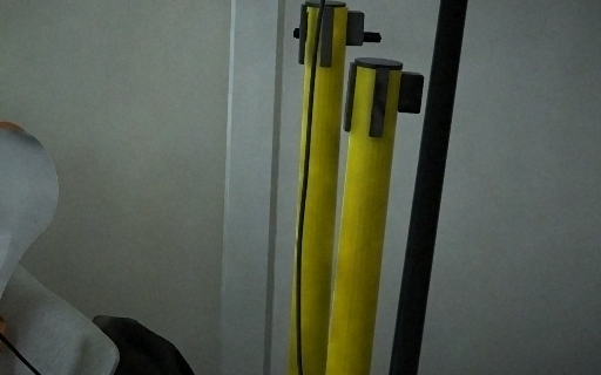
The barrier post seen at (362, 215) sits 3.1 m from the camera.
Seen from the camera, the spot at pixel (339, 266) lies further off than the spot at pixel (309, 130) by about 0.9 m.
The spot at pixel (439, 28) has a depth from the camera of 2.0 m.
Judging by eye, the spot at pixel (117, 343) is 3.6 m from the camera.
The vector from the barrier post seen at (362, 215) to the spot at pixel (439, 28) has a length of 1.1 m.
Along the camera's viewing axis, the spot at pixel (139, 349) is 3.5 m out.
Relative to the camera, the spot at pixel (130, 361) sits at a depth of 3.5 m.
Seen from the camera, the spot at pixel (342, 70) lies at a depth of 3.5 m.
